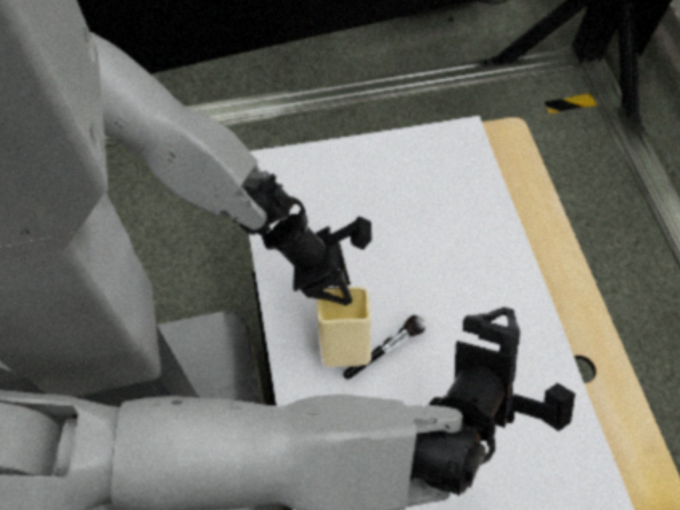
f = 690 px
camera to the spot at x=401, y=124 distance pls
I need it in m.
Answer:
around 2.19 metres
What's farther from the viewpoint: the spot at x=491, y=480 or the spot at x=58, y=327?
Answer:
the spot at x=491, y=480
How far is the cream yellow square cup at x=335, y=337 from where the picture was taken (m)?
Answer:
around 1.06 metres
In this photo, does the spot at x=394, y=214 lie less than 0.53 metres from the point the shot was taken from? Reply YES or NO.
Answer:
NO
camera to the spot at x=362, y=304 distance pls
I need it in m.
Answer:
around 1.12 metres
